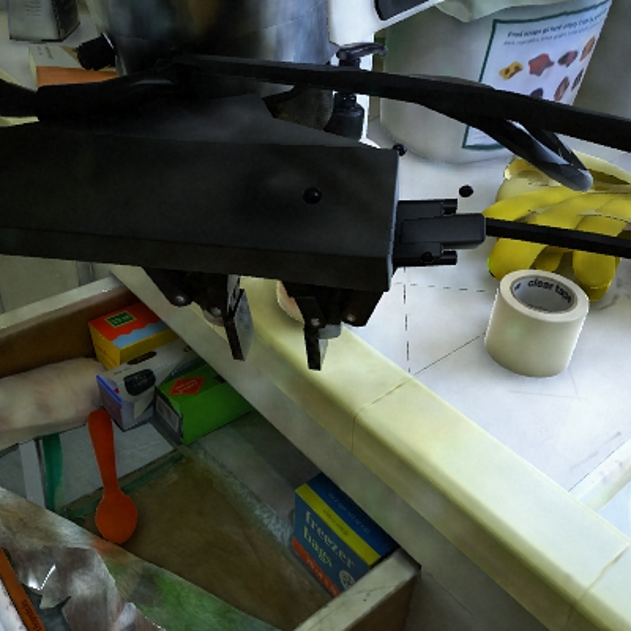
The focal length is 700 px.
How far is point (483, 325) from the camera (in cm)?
50.6
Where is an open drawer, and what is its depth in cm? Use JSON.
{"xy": [10, 343], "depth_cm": 66.6}
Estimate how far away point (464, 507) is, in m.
0.379
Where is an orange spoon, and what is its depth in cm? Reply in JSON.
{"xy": [122, 513], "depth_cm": 57.7}
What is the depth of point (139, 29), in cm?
22.0
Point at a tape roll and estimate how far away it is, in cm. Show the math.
Location: (549, 324)
Opposite edges: (518, 373), (551, 273)
Size in pixels = sqrt((551 - 518)**2 + (373 - 273)**2) = 105 px
True size ~ 7.2 cm
Distance from the camera = focal length * true size / size in pixels = 700 * 7.2 / 105 = 48.0 cm
